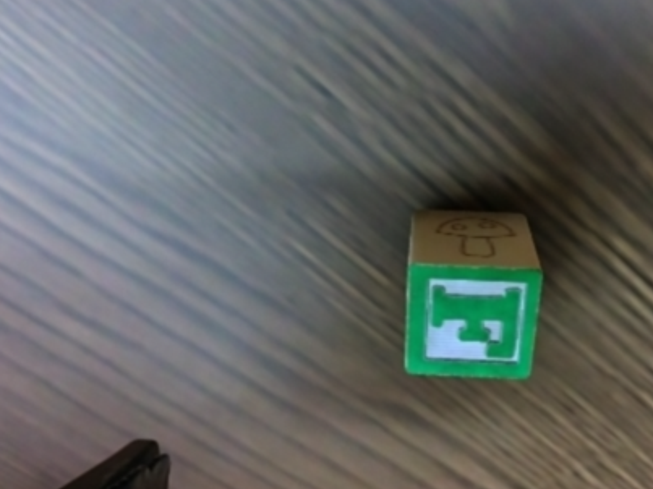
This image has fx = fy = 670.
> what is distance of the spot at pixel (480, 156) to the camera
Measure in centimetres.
16.2
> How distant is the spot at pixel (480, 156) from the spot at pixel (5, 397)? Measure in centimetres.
16.2
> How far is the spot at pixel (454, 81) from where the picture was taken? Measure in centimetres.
15.5
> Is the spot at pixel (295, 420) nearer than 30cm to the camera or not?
Yes
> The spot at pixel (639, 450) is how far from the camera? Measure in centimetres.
19.6
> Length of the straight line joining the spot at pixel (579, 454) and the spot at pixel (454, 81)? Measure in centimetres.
12.2
